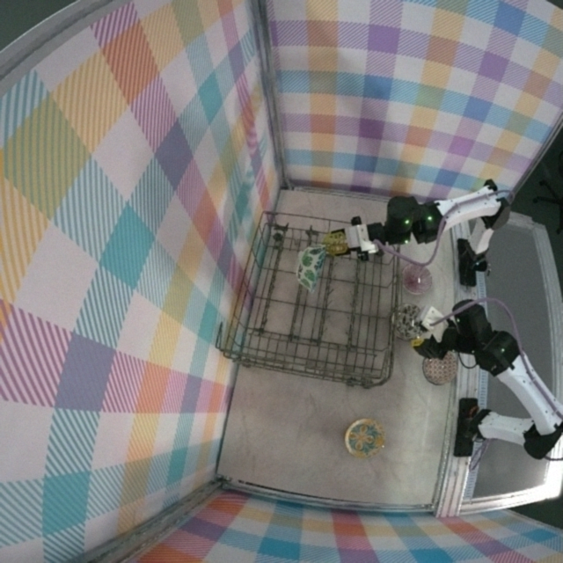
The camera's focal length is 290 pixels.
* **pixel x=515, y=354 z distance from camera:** 17 inches.
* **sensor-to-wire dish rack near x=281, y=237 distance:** 41 inches.
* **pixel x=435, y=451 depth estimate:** 29 inches.
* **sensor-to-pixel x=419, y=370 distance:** 33 inches.
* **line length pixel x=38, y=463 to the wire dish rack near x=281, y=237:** 38 inches.
